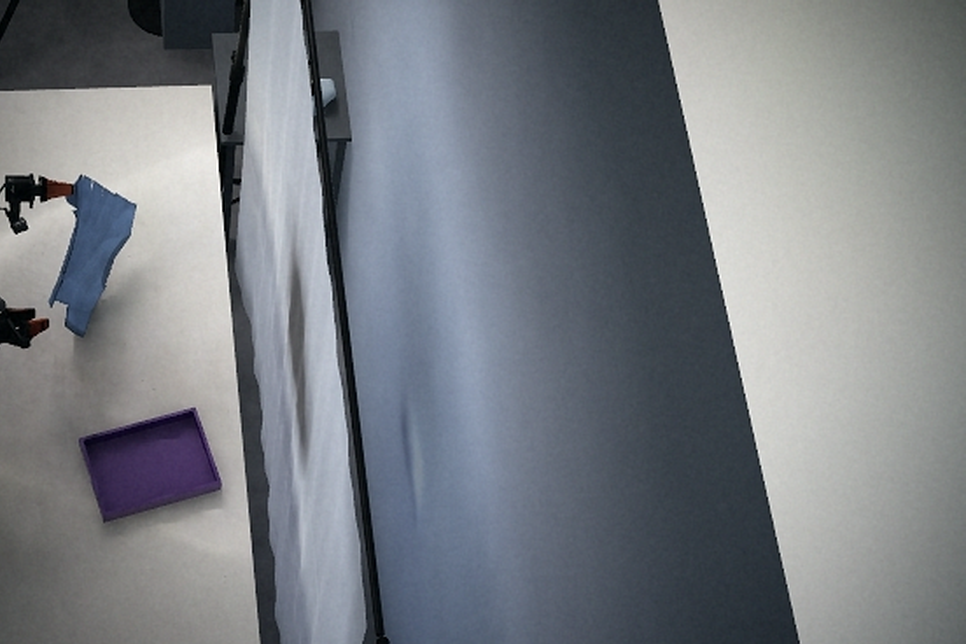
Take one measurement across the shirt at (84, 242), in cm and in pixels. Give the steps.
True size ≈ 27.9 cm
Edges: (58, 300), (109, 191)
Apparent size = √((109 − 58)² + (300 − 191)²) = 120 px
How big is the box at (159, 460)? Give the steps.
True size ≈ 28.2 cm
Edges: (91, 480), (209, 447)
Apparent size = √((209 − 91)² + (480 − 447)²) = 123 px
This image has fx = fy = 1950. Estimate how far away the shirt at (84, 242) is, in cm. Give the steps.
Depth = focal length × true size ÷ apparent size = 1950 × 27.9 ÷ 120 = 453.4 cm
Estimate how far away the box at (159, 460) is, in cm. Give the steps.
Depth = focal length × true size ÷ apparent size = 1950 × 28.2 ÷ 123 = 447.1 cm
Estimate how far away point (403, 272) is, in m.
4.479
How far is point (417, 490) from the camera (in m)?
4.437
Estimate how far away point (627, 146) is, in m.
2.573
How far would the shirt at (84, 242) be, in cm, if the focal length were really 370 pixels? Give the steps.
Depth = focal length × true size ÷ apparent size = 370 × 27.9 ÷ 120 = 86.0 cm
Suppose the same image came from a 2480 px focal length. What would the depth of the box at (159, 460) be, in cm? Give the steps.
Depth = focal length × true size ÷ apparent size = 2480 × 28.2 ÷ 123 = 568.6 cm
